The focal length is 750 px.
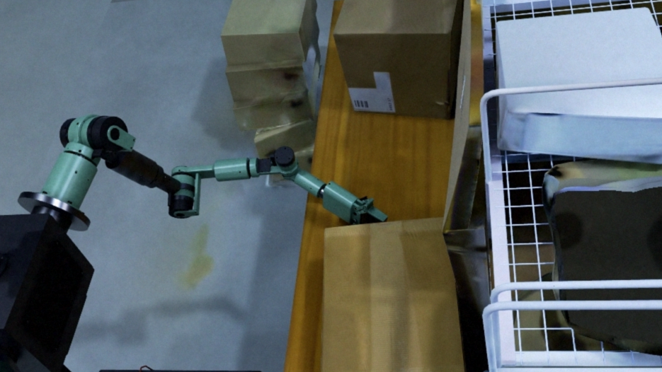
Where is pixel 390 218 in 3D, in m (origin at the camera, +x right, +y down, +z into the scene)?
(0.170, 0.092, 2.158)

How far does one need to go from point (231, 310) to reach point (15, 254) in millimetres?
1563

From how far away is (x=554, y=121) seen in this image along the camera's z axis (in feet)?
4.255

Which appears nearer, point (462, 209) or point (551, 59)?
point (551, 59)

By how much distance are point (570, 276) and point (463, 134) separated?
14.45 inches

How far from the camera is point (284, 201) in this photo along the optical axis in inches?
131.21

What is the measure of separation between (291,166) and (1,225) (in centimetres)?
78.0

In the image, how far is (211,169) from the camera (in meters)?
2.116

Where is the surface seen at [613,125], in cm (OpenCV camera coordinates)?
(47.5, -10.2, 127.3)

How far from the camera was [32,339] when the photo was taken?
59.27 inches

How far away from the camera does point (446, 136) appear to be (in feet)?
7.572

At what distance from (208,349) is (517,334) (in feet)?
5.758

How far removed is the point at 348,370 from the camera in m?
1.704

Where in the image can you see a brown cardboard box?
(399, 71)

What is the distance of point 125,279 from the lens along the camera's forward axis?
3.231 meters

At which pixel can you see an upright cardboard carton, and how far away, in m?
(473, 45), 1.425 m

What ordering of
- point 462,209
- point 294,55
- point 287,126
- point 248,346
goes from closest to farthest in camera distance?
1. point 462,209
2. point 248,346
3. point 294,55
4. point 287,126

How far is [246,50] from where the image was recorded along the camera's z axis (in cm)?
311.6

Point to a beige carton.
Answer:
[284,10]

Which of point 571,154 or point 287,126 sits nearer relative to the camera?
point 571,154
